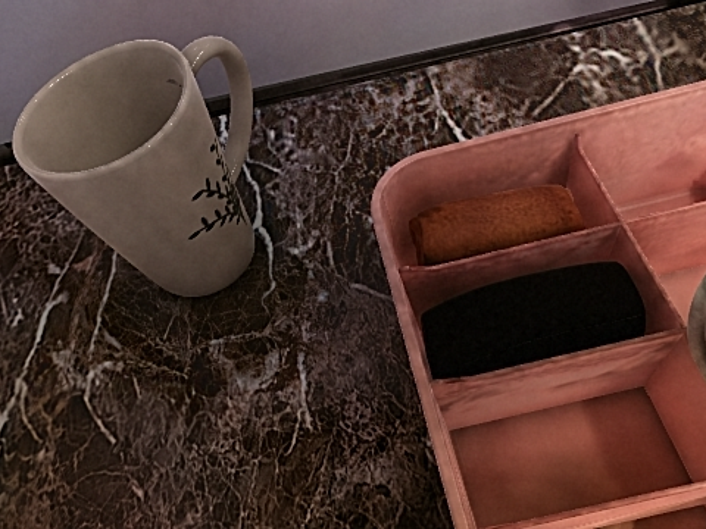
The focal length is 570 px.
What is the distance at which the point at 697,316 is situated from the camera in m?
0.195

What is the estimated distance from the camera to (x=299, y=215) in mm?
403

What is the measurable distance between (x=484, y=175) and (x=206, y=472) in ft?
0.745

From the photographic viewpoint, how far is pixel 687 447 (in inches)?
10.54

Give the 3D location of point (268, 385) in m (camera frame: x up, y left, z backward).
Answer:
(-0.072, 0.050, -0.336)

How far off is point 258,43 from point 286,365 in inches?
12.34

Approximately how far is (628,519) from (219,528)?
201mm

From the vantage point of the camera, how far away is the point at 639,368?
0.895 ft

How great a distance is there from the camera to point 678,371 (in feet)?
0.845

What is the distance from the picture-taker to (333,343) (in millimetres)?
345

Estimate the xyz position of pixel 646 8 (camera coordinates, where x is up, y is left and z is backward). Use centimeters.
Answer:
(22.9, -26.2, -50.8)

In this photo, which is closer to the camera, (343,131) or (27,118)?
(27,118)

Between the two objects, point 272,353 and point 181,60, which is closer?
point 181,60

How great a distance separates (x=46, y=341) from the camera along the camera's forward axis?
379mm

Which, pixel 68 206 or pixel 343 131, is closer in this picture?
pixel 68 206

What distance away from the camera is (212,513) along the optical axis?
0.990ft

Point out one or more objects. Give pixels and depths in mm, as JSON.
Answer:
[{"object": "beige mug", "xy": [147, 194], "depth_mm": 278}]

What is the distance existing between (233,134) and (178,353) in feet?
0.487
